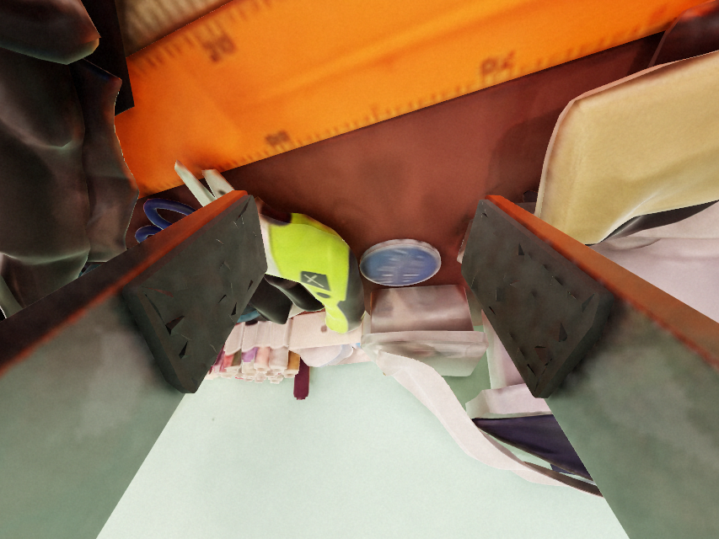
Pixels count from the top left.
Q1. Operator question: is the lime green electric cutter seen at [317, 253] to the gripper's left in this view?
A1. yes

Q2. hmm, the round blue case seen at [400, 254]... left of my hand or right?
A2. right

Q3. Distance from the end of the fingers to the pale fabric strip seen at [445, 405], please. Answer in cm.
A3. 20.0 cm

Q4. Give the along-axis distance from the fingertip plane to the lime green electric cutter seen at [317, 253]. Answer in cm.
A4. 8.5 cm

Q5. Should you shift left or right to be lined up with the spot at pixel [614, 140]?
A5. right

